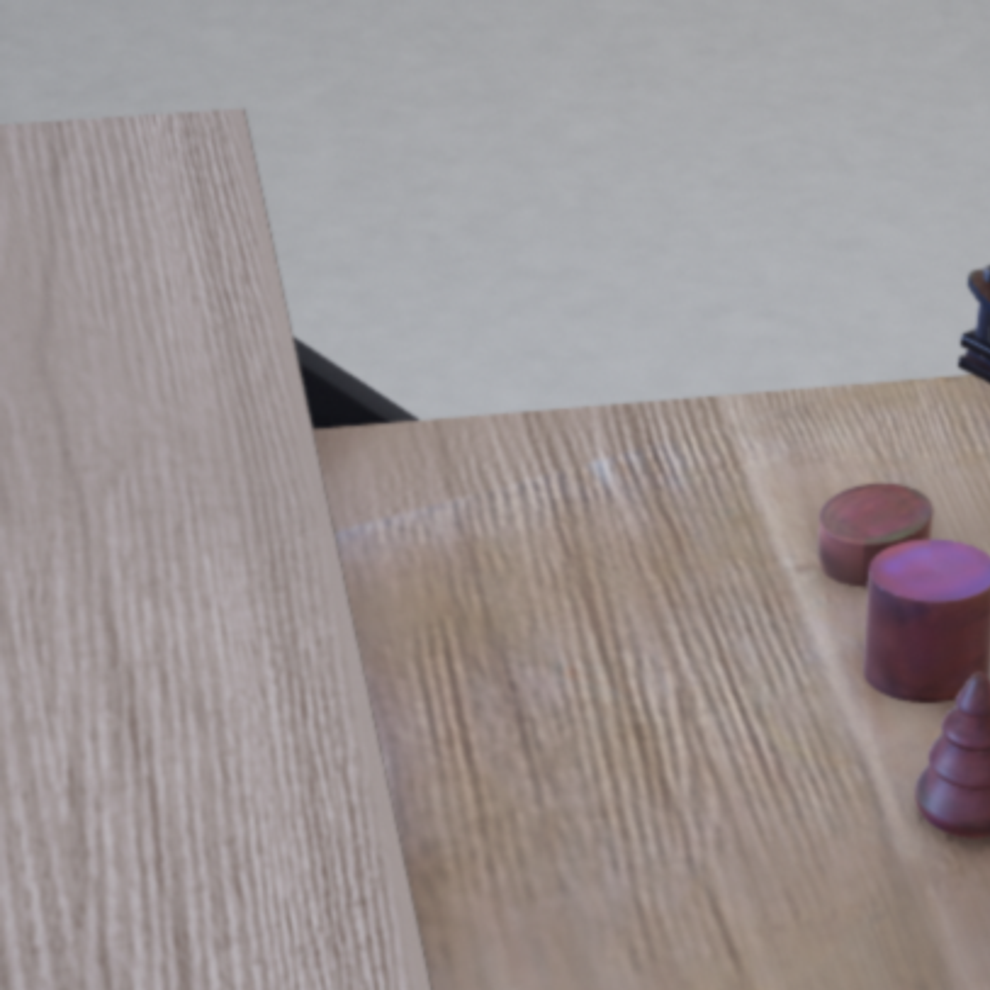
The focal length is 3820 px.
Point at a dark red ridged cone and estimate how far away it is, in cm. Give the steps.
Location: (962, 774)
Endpoints: (949, 710), (982, 836)
Span in the image = √((982 − 949)² + (836 − 710)²) = 130 px
True span ≈ 4.0 cm
Depth = focal length × true span / span in the image = 3820 × 4.0 / 130 = 117.5 cm
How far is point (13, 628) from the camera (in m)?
1.018
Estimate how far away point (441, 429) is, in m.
1.343
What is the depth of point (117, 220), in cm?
120.0
